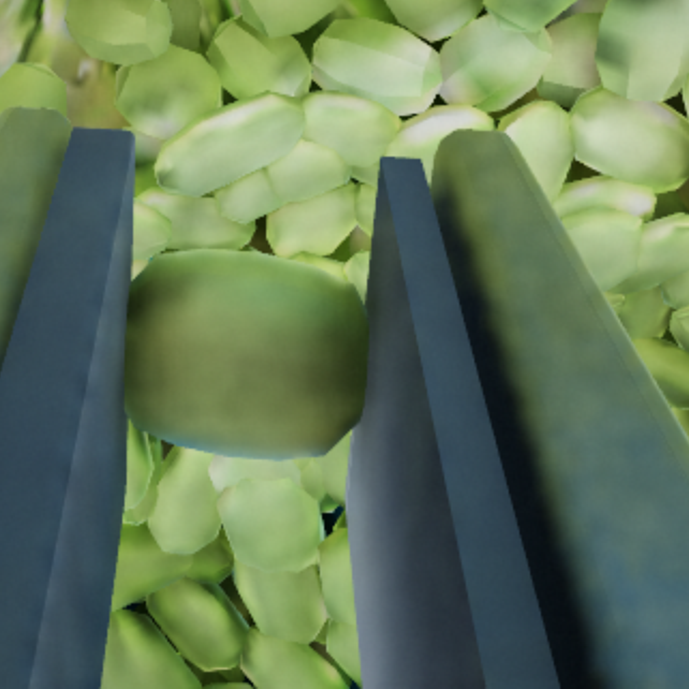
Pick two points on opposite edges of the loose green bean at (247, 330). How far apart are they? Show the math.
Real span ≈ 1.0 cm
Opposite edges: (238, 456), (253, 251)
Apparent span = √((253 − 238)² + (456 − 251)²) = 206 px
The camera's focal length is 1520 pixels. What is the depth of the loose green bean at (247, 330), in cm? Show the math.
Distance from the camera = focal length × real span ÷ apparent span = 1520 × 1.0 ÷ 206 = 7.4 cm
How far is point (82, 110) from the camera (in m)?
0.178
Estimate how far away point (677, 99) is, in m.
0.169
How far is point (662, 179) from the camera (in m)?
0.164
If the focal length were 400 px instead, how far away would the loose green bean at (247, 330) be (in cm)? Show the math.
Distance from the camera = focal length × real span ÷ apparent span = 400 × 1.0 ÷ 206 = 1.9 cm
